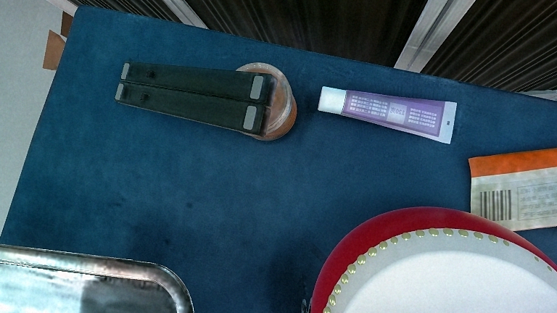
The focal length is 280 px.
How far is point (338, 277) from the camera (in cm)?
24.7
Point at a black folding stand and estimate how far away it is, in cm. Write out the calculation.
Location: (225, 88)
Edges: (189, 120), (201, 67)
Span in pixels = √((201 − 189)² + (120 − 67)²) = 54 px
True span ≈ 6.3 cm
Distance from the camera = focal length × true span ÷ span in pixels = 280 × 6.3 ÷ 54 = 32.7 cm
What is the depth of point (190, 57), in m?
0.41
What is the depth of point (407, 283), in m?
0.22
